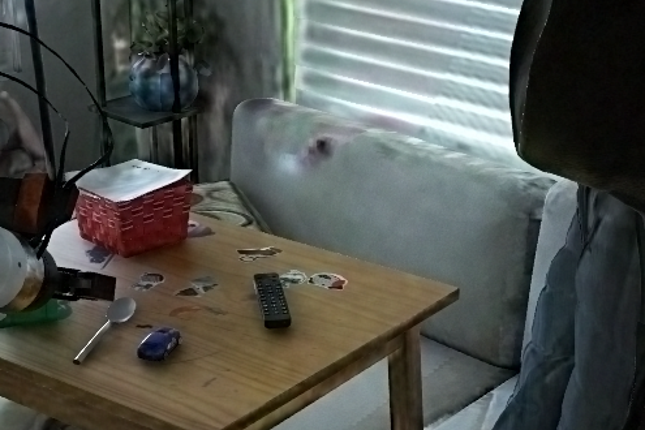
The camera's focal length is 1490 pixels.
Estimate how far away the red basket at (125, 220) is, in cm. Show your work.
True span ≈ 15.8 cm
Edges: (78, 224), (188, 215)
Span in pixels = √((188 - 78)² + (224 - 215)²) = 110 px
Depth = focal length × true span / span in pixels = 1490 × 15.8 / 110 = 214.0 cm
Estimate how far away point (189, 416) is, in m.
1.643
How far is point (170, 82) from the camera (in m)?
3.662
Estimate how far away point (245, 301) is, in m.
1.935
